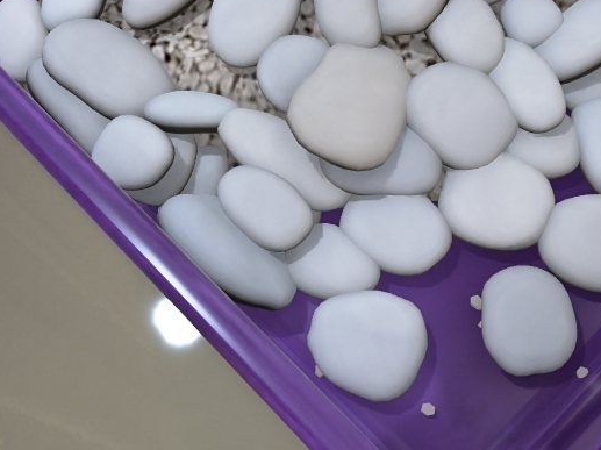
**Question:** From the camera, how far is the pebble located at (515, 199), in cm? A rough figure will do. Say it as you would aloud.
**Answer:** Twenty-two centimetres

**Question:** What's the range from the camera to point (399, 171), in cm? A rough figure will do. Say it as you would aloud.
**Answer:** Twenty-two centimetres

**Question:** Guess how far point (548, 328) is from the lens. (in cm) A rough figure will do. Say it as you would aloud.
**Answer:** Twenty centimetres

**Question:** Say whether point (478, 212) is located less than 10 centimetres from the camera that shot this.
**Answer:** No

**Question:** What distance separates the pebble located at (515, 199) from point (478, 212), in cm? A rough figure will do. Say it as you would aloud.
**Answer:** One centimetre

